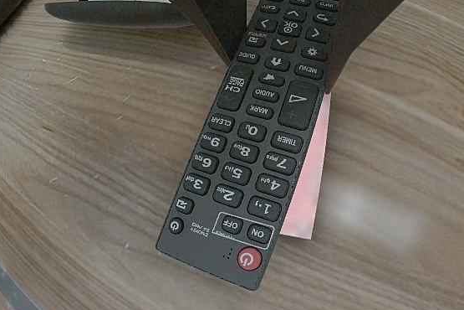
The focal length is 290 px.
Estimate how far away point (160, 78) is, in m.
0.195
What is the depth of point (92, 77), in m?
0.210
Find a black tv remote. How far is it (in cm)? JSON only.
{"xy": [231, 194], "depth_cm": 10.3}
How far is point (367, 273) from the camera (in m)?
0.133
